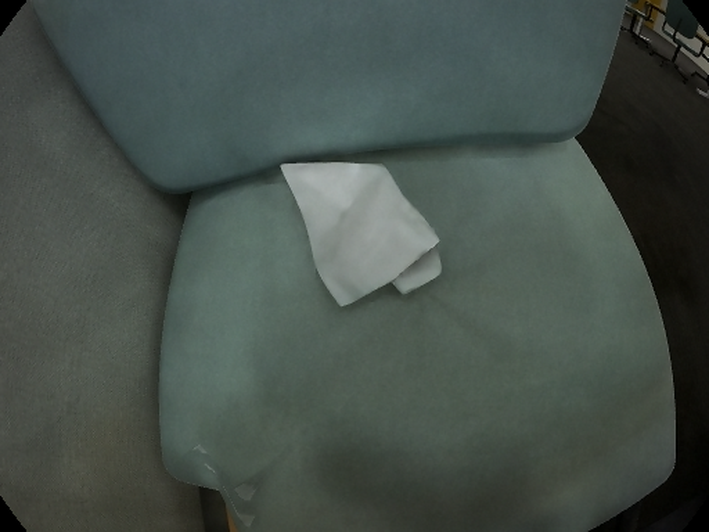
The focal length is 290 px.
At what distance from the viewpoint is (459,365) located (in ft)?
0.771

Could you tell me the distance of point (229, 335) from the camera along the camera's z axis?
0.280 m

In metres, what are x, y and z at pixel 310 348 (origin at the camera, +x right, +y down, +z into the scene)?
(-0.041, 0.077, 0.262)

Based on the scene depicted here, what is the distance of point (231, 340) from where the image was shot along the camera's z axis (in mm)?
278

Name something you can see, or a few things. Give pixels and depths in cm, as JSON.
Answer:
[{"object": "white tissue", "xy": [345, 236], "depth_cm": 26.6}]

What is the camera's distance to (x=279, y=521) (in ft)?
0.636

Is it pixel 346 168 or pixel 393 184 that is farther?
pixel 346 168

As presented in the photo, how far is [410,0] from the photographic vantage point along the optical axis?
0.162 metres

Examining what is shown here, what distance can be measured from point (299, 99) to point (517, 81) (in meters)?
0.217

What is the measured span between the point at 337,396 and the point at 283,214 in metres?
0.213

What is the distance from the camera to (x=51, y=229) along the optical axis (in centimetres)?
17.0

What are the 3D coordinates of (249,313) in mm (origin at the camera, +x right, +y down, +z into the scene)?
(-109, 50, 287)

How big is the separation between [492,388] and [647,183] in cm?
137.8

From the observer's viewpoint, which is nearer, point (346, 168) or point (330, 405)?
point (330, 405)

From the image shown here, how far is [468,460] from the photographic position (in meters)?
0.198

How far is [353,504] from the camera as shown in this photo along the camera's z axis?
0.196m

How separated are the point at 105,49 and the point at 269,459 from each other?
1.391 feet

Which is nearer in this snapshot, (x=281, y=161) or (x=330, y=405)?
(x=330, y=405)
